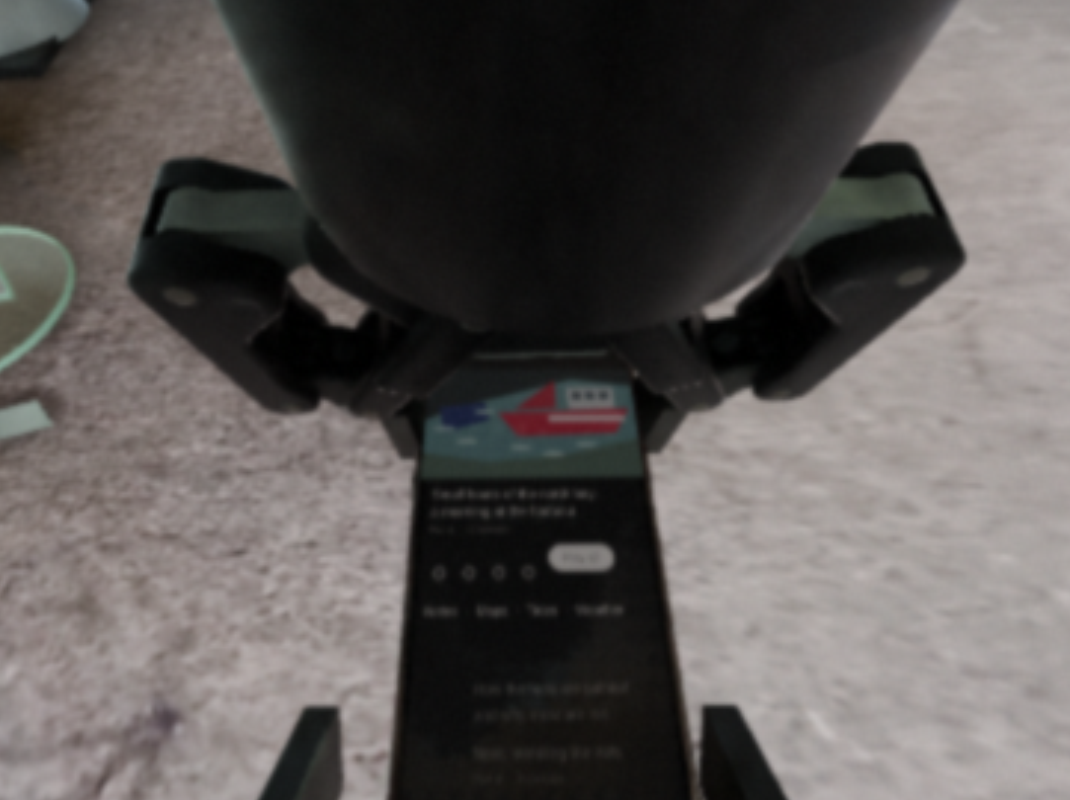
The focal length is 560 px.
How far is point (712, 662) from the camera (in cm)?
22.1
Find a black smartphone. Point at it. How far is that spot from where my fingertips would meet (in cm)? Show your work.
Where the fingertips would meet: at (520, 700), depth ≈ 14.5 cm
Black smartphone: at (576, 703), depth ≈ 13.7 cm
Forward = object depth − fingertip depth = 13.7 − 14.5 = -0.8 cm
Right of the fingertips ≈ 1.4 cm
Down from the fingertips ≈ -0.4 cm
Distance = √(forward² + right² + down²) = √((-0.8)² + 1.4² + (-0.4)²) = 1.7 cm
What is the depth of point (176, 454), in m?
0.272
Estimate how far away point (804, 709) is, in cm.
21.2
